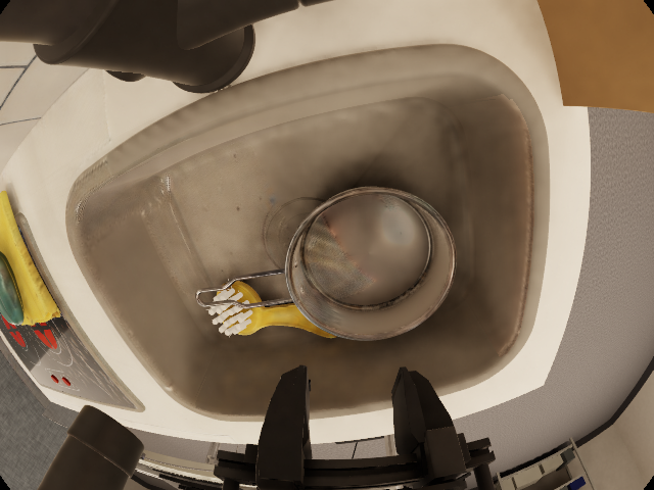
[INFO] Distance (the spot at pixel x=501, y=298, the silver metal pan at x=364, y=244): 9 cm.
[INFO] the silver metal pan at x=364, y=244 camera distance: 18 cm.
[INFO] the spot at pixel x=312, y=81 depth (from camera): 8 cm.
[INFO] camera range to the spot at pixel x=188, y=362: 18 cm.
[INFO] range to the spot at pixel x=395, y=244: 17 cm.
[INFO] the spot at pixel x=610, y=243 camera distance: 77 cm.
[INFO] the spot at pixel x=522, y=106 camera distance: 8 cm.
